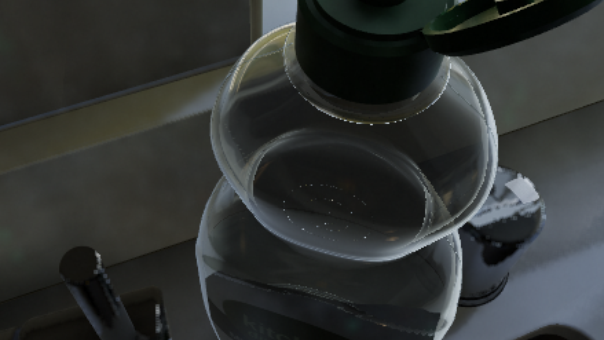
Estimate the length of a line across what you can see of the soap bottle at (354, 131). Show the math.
Actual size: about 6.0 cm
Edges: (230, 70), (487, 196)
Apparent size = sqrt((487 - 230)^2 + (196 - 70)^2) = 286 px
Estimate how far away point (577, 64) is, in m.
0.321
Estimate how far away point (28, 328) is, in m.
0.199
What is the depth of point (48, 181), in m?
0.238
